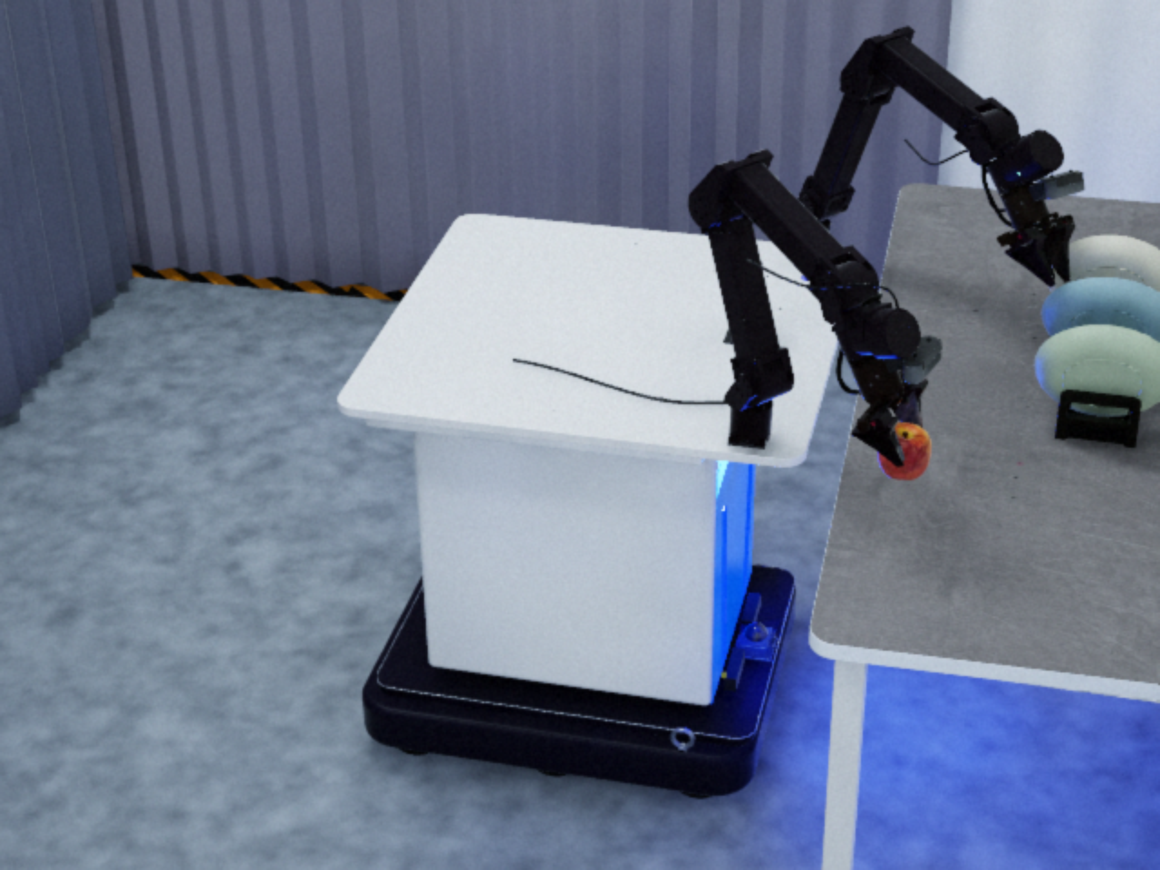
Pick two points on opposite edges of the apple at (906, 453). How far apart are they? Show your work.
True size ≈ 7.9 cm
Opposite edges: (890, 478), (923, 429)
Size in the image = √((923 − 890)² + (478 − 429)²) = 59 px
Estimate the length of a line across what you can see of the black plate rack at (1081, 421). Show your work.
True size ≈ 11.4 cm
Opposite edges: (1056, 413), (1138, 422)
Size in the image = √((1138 − 1056)² + (422 − 413)²) = 82 px
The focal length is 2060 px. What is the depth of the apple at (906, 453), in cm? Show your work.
Distance from the camera = focal length × true size ÷ size in the image = 2060 × 7.9 ÷ 59 = 275.8 cm
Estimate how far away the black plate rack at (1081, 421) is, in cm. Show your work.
Distance from the camera = focal length × true size ÷ size in the image = 2060 × 11.4 ÷ 82 = 286.4 cm
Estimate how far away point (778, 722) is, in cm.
364.6
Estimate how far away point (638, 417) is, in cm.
307.6
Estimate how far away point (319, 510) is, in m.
4.237
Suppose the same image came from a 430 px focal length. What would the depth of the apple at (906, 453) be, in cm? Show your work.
Distance from the camera = focal length × true size ÷ size in the image = 430 × 7.9 ÷ 59 = 57.6 cm
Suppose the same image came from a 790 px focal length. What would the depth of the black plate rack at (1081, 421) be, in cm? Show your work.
Distance from the camera = focal length × true size ÷ size in the image = 790 × 11.4 ÷ 82 = 109.8 cm
